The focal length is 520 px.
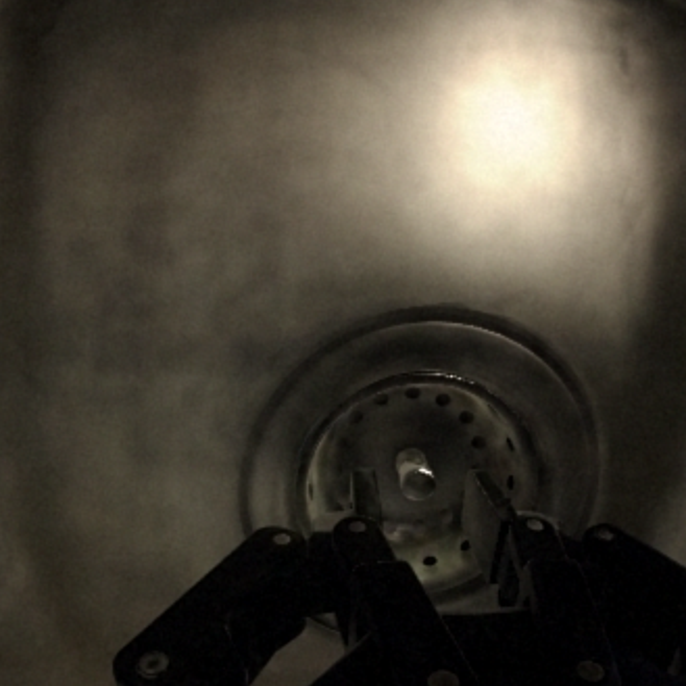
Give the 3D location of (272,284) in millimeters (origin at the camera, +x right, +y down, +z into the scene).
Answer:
(-19, -16, 141)

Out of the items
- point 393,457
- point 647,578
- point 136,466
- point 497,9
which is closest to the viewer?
point 647,578

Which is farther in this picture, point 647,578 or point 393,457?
point 393,457

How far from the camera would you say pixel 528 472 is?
0.161 m

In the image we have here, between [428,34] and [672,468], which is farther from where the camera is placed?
[672,468]

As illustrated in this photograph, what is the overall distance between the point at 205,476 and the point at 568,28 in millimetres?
174

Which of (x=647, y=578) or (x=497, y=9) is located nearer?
(x=647, y=578)

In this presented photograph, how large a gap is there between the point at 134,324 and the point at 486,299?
9.9cm

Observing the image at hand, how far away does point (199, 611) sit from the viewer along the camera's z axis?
85mm

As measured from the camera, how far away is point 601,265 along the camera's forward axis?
14.2 centimetres

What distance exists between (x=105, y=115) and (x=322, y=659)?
0.195 m

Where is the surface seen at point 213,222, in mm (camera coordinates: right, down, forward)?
(-34, -34, 137)

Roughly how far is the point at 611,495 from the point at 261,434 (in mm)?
119

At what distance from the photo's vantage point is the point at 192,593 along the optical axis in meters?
0.091

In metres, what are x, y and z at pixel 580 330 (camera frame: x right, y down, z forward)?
(0.071, -0.006, 0.146)

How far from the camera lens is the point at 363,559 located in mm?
105

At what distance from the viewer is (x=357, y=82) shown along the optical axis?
130 millimetres

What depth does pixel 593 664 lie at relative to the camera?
0.066 m

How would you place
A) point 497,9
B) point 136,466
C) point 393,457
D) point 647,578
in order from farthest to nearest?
point 393,457 → point 136,466 → point 497,9 → point 647,578

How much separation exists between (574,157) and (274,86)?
0.084m

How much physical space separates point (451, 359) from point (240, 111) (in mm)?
90

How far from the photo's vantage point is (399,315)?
14.5cm

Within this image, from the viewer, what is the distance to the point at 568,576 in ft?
0.299
